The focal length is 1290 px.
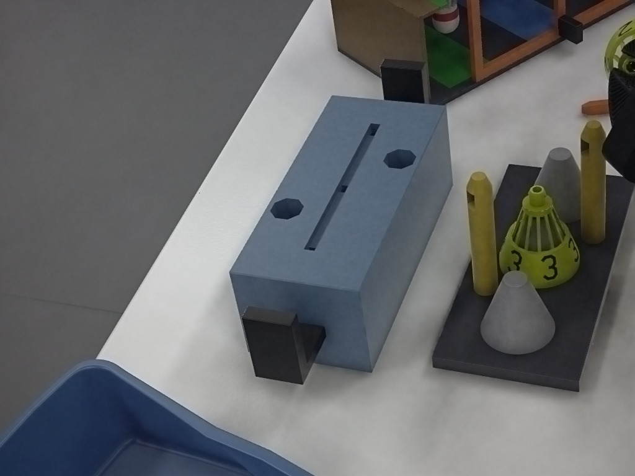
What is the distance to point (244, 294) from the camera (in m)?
1.013

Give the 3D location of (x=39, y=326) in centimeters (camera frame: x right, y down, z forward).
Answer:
(-50.0, 16.0, 231.9)

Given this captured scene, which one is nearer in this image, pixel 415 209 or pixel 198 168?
pixel 415 209

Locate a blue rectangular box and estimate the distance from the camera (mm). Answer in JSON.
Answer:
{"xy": [340, 198], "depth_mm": 1063}

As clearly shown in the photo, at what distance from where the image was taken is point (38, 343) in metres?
2.286

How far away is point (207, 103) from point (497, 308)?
1868 millimetres

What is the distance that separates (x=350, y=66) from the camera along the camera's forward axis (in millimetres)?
1367

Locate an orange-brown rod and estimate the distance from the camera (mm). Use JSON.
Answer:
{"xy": [591, 106], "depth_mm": 1236}

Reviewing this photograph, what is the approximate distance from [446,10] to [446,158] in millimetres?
201

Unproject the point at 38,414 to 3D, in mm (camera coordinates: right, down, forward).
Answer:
(-198, 125, 911)

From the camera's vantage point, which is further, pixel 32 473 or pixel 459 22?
pixel 459 22

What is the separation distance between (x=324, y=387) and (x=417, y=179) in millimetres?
192

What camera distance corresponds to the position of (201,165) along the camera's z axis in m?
2.621

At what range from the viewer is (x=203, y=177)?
2.588m

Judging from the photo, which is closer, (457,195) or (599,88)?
(457,195)

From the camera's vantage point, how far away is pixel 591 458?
0.930m

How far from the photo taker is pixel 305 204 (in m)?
1.053

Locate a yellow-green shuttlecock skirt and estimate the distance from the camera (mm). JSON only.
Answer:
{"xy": [537, 202], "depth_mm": 1027}

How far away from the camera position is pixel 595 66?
1307 millimetres

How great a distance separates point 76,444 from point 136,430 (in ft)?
0.178
